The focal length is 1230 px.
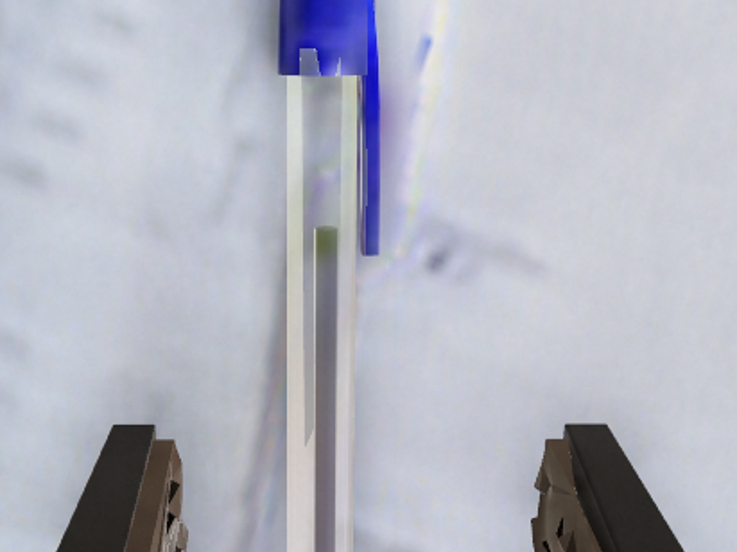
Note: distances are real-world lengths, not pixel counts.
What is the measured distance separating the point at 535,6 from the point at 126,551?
8.0 centimetres

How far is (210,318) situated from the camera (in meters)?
0.148

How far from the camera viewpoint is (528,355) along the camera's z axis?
0.151 m

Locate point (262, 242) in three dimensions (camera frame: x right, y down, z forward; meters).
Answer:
(-0.013, -0.004, 0.146)

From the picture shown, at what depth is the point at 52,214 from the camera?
144mm

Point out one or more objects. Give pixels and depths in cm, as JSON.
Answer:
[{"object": "ballpoint pen", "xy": [323, 336], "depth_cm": 14.2}]

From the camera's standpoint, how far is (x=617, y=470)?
111 millimetres

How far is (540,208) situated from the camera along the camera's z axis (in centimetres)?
14.8

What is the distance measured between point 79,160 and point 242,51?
2.3 cm

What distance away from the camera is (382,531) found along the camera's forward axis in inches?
6.08

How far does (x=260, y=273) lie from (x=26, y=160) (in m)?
0.030

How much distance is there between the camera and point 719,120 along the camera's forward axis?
14.7cm

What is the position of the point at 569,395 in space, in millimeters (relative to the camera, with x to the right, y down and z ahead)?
(25, 15, 153)

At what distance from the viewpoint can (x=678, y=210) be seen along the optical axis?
0.149 meters
